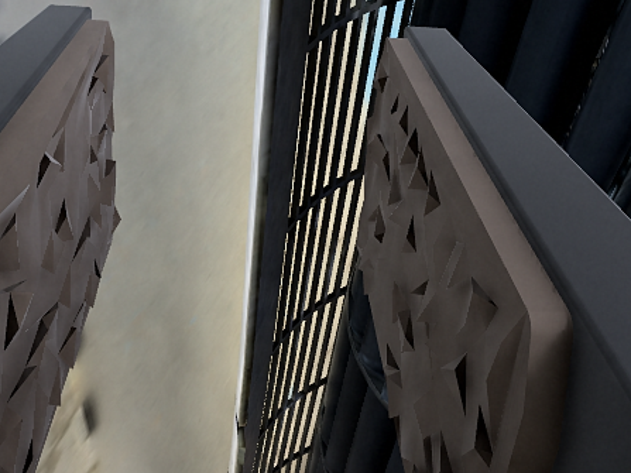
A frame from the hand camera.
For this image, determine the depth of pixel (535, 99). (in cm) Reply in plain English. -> Along the camera's viewing axis, pixel (535, 99) is 12.6 cm out.
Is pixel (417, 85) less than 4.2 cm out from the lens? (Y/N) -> N
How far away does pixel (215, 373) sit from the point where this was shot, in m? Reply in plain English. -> In this image, the depth of pixel (215, 373) is roughly 0.554 m.
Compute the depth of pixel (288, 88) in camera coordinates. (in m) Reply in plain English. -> The camera is separated from pixel (288, 88) by 0.195 m.
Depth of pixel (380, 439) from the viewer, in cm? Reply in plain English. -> In camera coordinates, pixel (380, 439) has a depth of 22.6 cm.
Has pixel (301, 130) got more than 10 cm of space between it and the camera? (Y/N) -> Y
